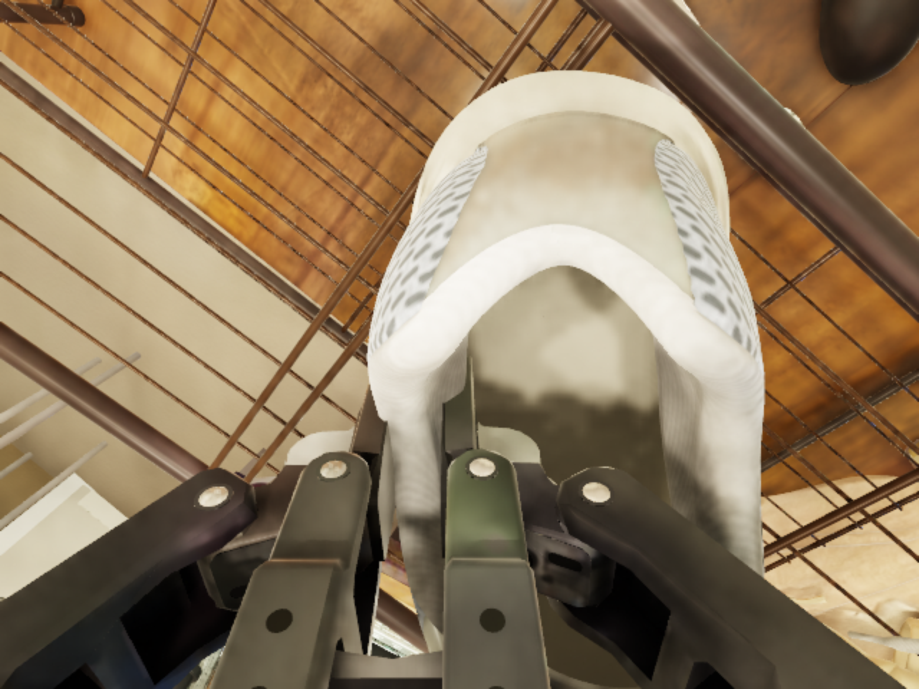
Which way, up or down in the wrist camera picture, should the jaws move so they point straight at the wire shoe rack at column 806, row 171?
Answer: Camera frame says up.
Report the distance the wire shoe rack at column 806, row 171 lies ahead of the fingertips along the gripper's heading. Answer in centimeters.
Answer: Approximately 4.5 centimeters.
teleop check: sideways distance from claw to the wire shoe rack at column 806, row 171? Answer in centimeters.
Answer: For the wire shoe rack at column 806, row 171: 10.8 centimeters to the right.
